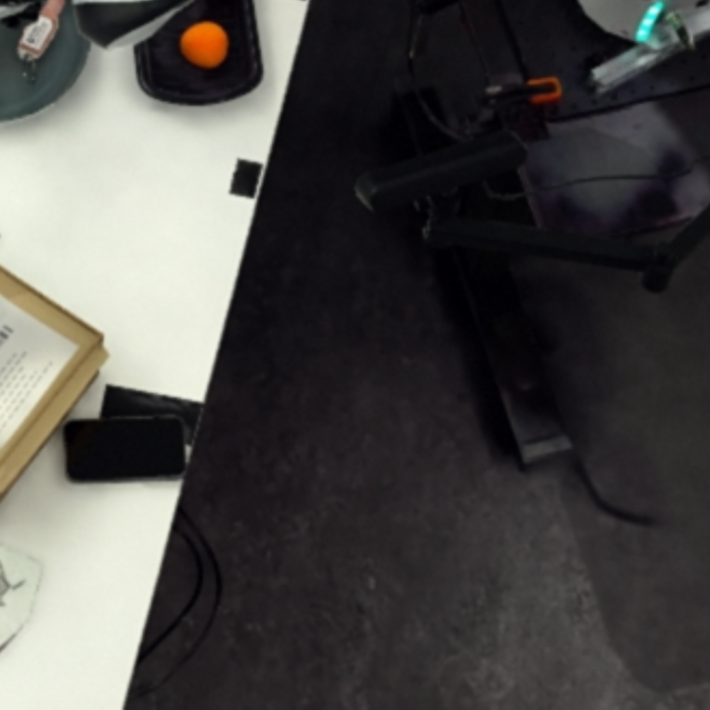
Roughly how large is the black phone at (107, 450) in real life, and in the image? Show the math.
Real size ≈ 13.9 cm
Opposite edges: (63, 452), (185, 447)
Apparent size = √((185 − 63)² + (452 − 447)²) = 122 px
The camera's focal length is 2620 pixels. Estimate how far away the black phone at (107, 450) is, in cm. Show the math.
Distance = focal length × real size ÷ apparent size = 2620 × 13.9 ÷ 122 = 298.5 cm
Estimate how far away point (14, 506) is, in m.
2.96
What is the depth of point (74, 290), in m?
3.08
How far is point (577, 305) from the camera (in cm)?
392.3
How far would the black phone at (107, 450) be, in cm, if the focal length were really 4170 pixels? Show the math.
Distance = focal length × real size ÷ apparent size = 4170 × 13.9 ÷ 122 = 475.1 cm
